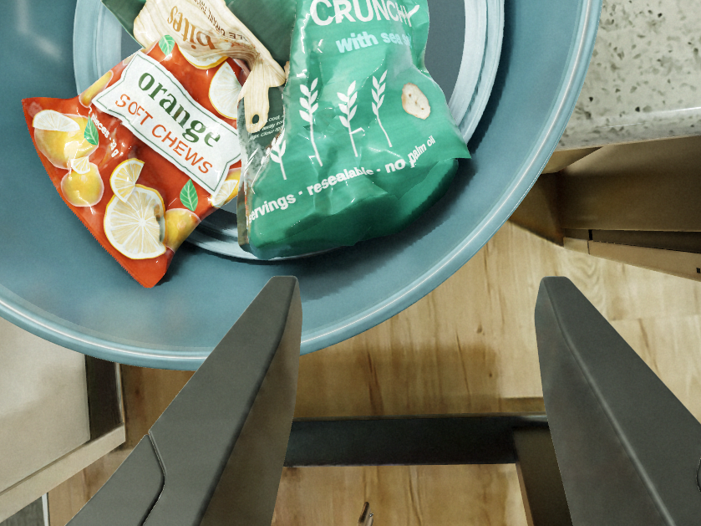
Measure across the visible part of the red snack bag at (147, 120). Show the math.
True size ≈ 8.4 cm
Endpoints: (121, 61), (195, 227)
Size in pixels = √((195 - 121)² + (227 - 61)²) = 182 px
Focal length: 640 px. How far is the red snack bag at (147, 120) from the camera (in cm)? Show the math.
Distance = focal length · true size / size in pixels = 640 · 8.4 / 182 = 29.5 cm
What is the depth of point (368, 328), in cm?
22.3
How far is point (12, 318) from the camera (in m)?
0.238
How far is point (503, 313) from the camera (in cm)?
119.7
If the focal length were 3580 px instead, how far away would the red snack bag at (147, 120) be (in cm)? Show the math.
Distance = focal length · true size / size in pixels = 3580 · 8.4 / 182 = 165.2 cm
